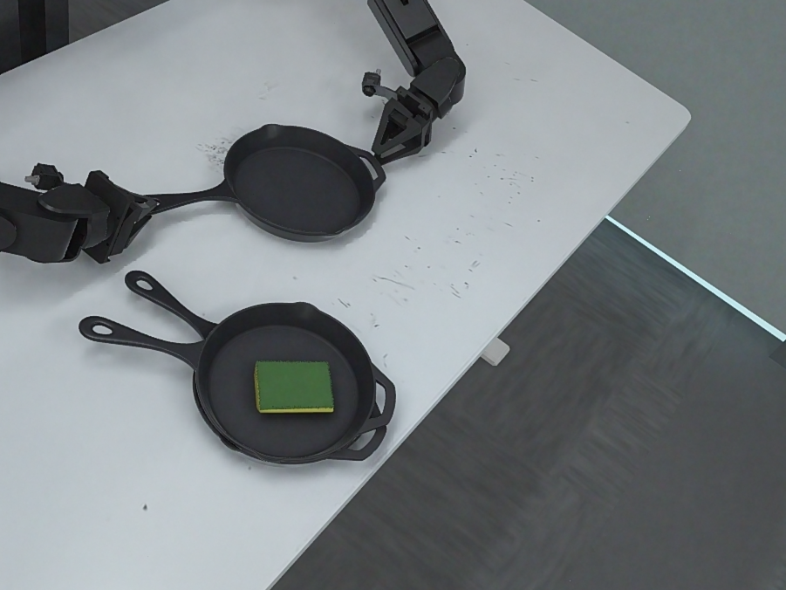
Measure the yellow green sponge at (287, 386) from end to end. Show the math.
Real span ~ 9.3 cm
Endpoints: (254, 386), (331, 386)
Apparent span = 331 - 254 = 77 px
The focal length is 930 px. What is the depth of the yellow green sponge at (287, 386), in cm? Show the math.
Distance from the camera = focal length * real span / apparent span = 930 * 9.3 / 77 = 112.3 cm
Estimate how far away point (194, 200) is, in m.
1.265
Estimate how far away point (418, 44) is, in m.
1.473
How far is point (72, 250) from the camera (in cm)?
111.7
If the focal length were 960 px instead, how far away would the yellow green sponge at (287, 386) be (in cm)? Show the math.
Distance from the camera = focal length * real span / apparent span = 960 * 9.3 / 77 = 115.9 cm
